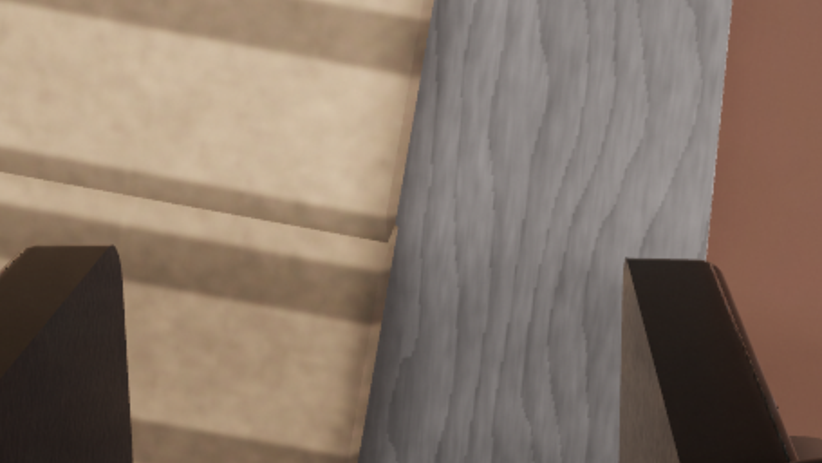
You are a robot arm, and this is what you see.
The gripper is lined up with pixel (186,29) once it moves 0.031 metres to the left and 0.017 metres up.
Right now, pixel (443,310) is 0.075 metres from the gripper tips.
Depth-wise, along the approach, pixel (186,29) lies in front of the fingers by 0.071 metres.
